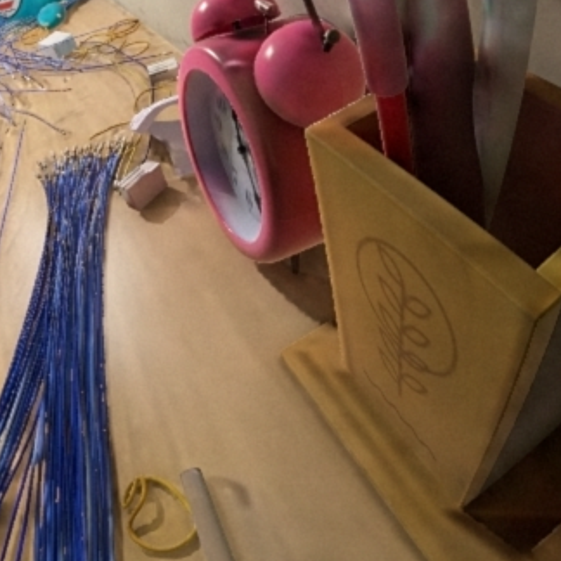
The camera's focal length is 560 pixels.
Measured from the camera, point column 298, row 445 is 20.2 centimetres away.
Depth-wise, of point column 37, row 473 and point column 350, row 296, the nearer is point column 350, row 296.
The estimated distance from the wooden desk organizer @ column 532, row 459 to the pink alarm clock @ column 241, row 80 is 16.5 centimetres.
